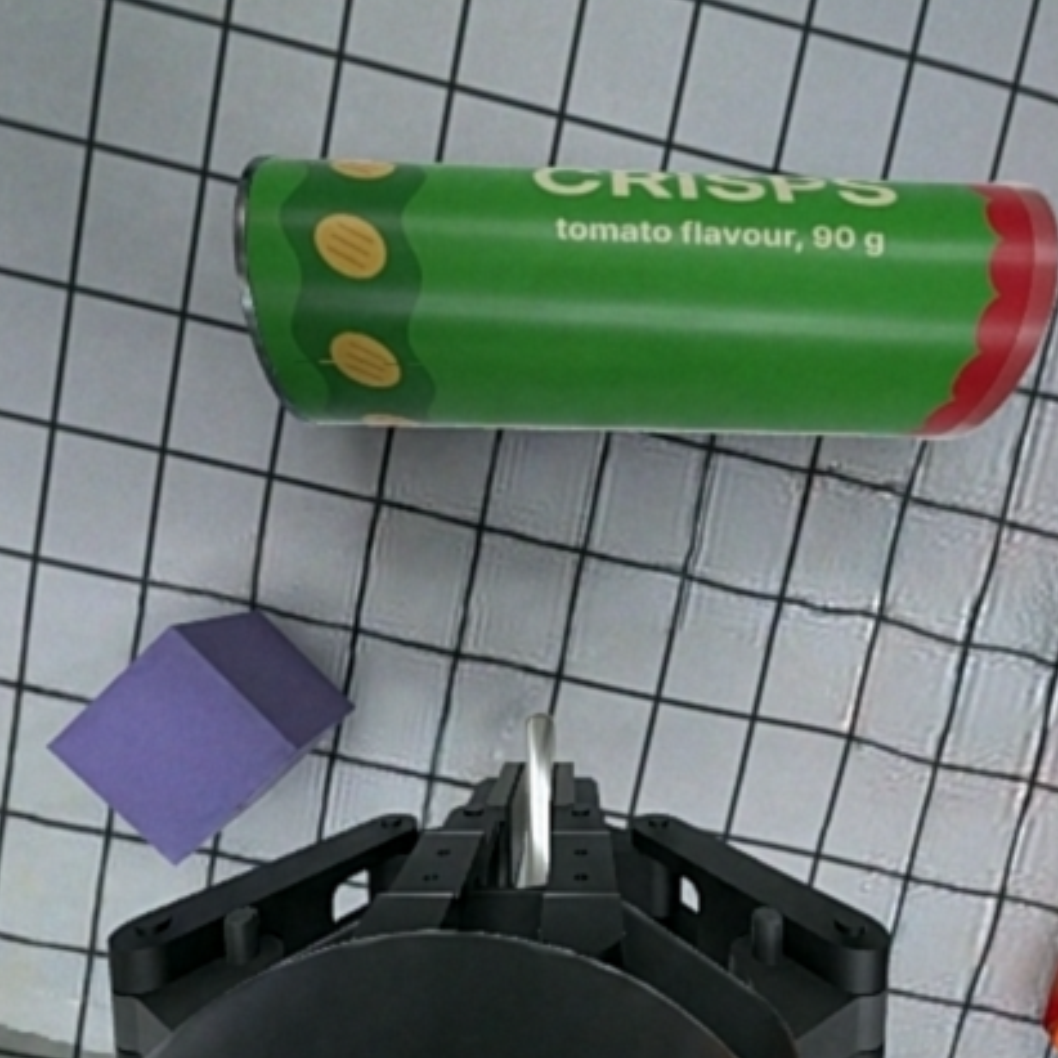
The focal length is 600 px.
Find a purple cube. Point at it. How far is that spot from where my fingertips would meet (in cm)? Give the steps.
Where the fingertips would meet: at (537, 804), depth ≈ 18.1 cm
Purple cube: at (150, 765), depth ≈ 17.3 cm
Ahead = object depth - fingertip depth = 17.3 - 18.1 = -0.8 cm
Right of the fingertips ≈ -11.1 cm
Down from the fingertips ≈ -1.3 cm
Straight-line distance = sqrt(ahead^2 + right^2 + down^2) = sqrt((-0.8)^2 + (-11.1)^2 + (-1.3)^2) = 11.2 cm
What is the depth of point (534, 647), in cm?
22.5
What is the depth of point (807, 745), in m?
0.232
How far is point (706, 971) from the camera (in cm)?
8.9
